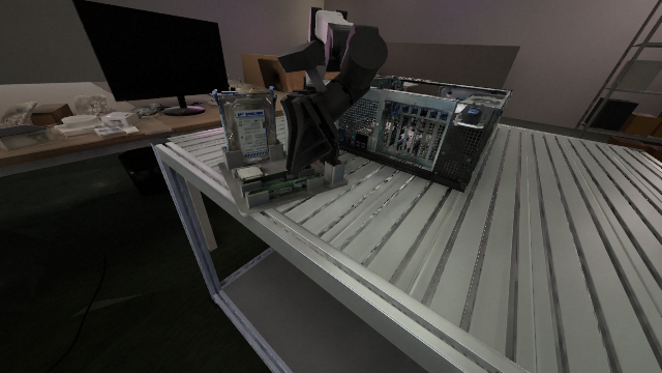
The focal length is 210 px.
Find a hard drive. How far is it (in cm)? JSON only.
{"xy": [246, 123], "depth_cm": 44.3}
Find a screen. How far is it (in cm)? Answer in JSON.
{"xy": [156, 61], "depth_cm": 95.1}
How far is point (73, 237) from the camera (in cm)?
132.5
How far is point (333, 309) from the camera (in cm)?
90.5
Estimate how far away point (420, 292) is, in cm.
25.2
